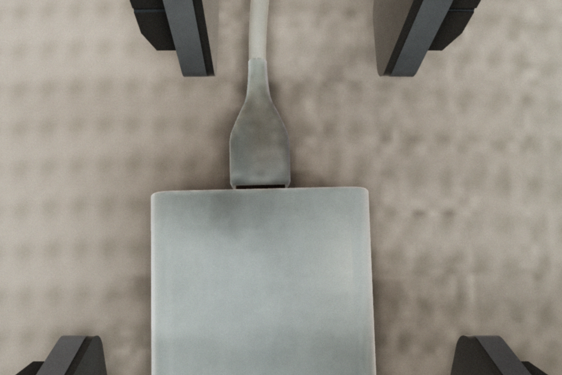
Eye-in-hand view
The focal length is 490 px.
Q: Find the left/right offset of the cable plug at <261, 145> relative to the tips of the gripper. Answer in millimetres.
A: left 4 mm
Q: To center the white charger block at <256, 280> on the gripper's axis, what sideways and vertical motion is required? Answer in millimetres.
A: left 5 mm, then up 17 mm
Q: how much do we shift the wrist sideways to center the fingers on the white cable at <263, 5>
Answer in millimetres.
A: left 3 mm
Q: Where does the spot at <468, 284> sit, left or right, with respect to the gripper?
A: right
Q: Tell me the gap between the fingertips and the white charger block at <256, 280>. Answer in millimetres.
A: ~19 mm
